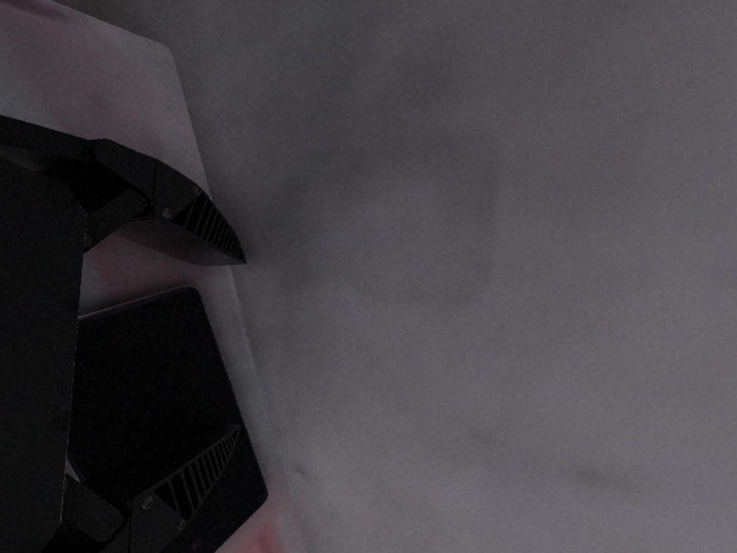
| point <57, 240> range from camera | 58 mm |
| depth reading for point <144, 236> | 113 mm |
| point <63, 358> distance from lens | 56 mm |
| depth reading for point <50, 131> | 71 mm |
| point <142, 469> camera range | 99 mm |
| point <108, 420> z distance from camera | 122 mm |
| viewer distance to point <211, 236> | 130 mm |
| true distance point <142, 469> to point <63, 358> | 72 mm |
